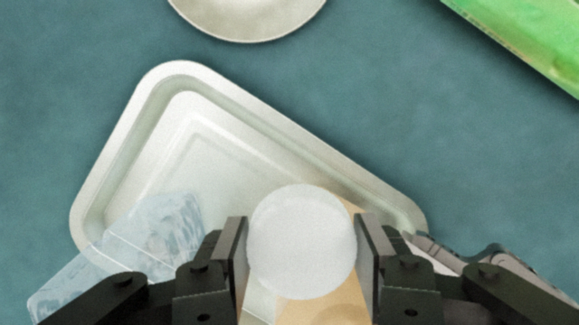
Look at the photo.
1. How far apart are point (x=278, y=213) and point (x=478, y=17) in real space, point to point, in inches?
7.8in
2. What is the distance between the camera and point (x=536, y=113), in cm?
31.7cm
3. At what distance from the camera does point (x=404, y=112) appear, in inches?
12.5in
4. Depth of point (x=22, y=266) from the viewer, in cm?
35.5cm
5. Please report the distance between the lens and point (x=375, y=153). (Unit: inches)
12.9in
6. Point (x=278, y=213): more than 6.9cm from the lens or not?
yes
